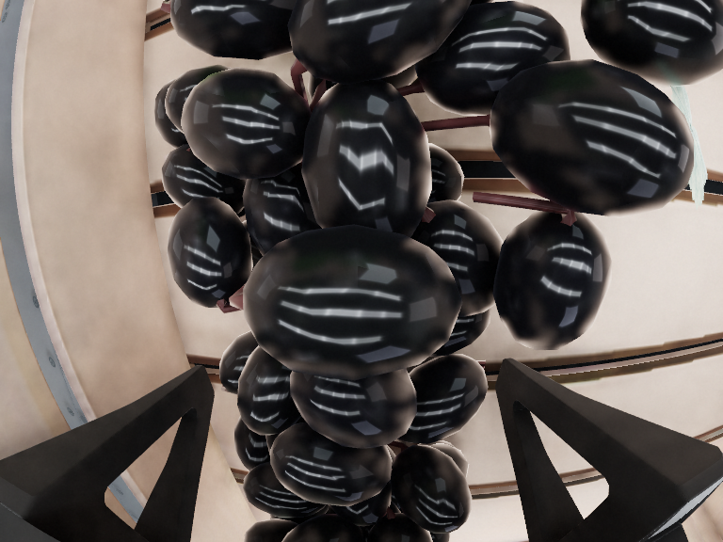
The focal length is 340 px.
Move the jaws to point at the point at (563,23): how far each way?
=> 68 millimeters right; 117 millimeters up
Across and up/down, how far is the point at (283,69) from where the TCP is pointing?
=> 21 millimeters left; 95 millimeters up
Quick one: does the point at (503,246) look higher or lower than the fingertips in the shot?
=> Higher
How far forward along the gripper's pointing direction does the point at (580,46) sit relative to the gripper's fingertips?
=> Roughly 20 millimeters
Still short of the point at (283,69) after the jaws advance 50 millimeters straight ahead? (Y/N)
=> N
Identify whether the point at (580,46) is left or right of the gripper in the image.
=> Right
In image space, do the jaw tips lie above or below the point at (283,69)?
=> Below
